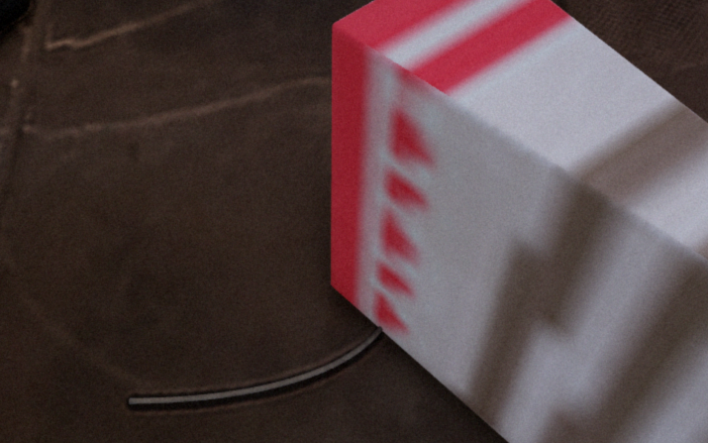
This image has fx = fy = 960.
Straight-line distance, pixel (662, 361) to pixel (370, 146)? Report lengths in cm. ~6.7 cm
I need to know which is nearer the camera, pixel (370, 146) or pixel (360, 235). Pixel (370, 146)
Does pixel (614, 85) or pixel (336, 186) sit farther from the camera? Pixel (336, 186)
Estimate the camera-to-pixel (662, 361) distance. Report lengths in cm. ~15.8 cm
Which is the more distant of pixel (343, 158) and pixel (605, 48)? Pixel (343, 158)
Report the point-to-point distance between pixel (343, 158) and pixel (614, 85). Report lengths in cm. ~6.3 cm
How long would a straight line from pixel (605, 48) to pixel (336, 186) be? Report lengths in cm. ~7.1 cm
